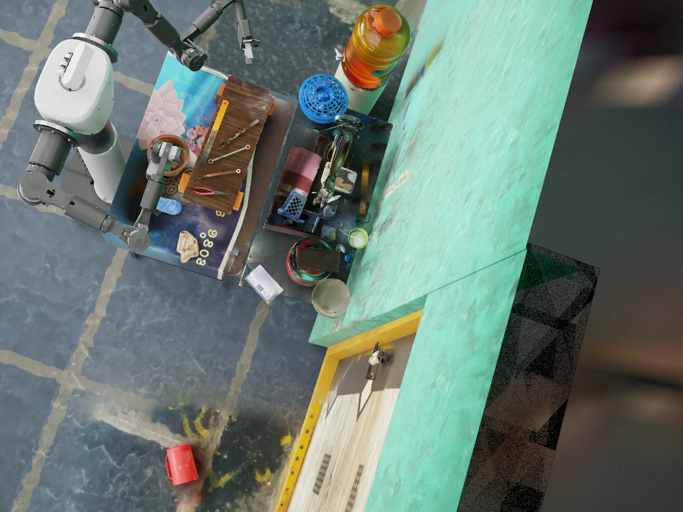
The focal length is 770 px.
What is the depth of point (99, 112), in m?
2.783
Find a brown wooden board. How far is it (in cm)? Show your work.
Pixel: (241, 106)
Edge pixels: (205, 206), (249, 82)
Apparent size = √((249 - 205)² + (206 - 82)²) = 132 px
Actual size ≈ 59.1 cm
Distance from the camera = focal length × actual size / apparent size = 770 × 59.1 / 132 = 344.8 cm
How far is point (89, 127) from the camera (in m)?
2.788
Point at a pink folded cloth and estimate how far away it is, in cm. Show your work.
Pixel: (295, 173)
Edge pixels: (282, 170), (312, 181)
Apparent size = √((312 - 282)² + (181 - 170)²) = 32 px
Actual size ≈ 14.5 cm
Distance from the camera = focal length × actual size / apparent size = 770 × 14.5 / 32 = 348.9 cm
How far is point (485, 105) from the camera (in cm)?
225.6
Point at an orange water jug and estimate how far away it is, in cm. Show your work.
Pixel: (364, 64)
Edge pixels: (352, 30), (397, 62)
Apparent size = √((397 - 352)² + (62 - 30)²) = 55 px
Actual size ≈ 25.9 cm
Distance from the camera = focal length × actual size / apparent size = 770 × 25.9 / 55 = 362.6 cm
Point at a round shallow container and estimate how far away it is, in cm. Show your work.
Pixel: (337, 300)
Edge pixels: (324, 316), (336, 279)
Apparent size = √((336 - 324)² + (316 - 279)²) = 39 px
Actual size ≈ 17.4 cm
Distance from the camera = focal length × actual size / apparent size = 770 × 17.4 / 39 = 343.5 cm
